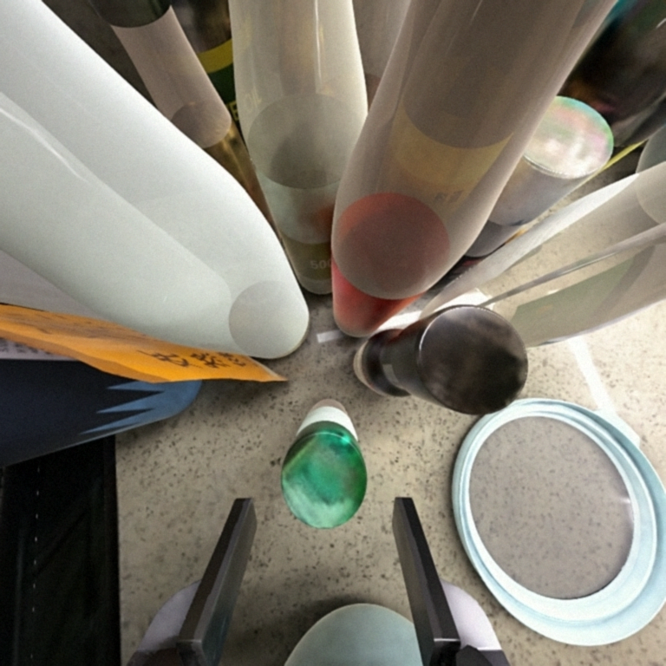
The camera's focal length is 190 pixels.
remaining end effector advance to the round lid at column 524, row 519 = 5.1 cm.
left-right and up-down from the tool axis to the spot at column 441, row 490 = Right: 11.0 cm, down: 9.4 cm.
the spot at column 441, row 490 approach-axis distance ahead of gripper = 6.6 cm.
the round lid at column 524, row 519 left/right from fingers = Right: 18.1 cm.
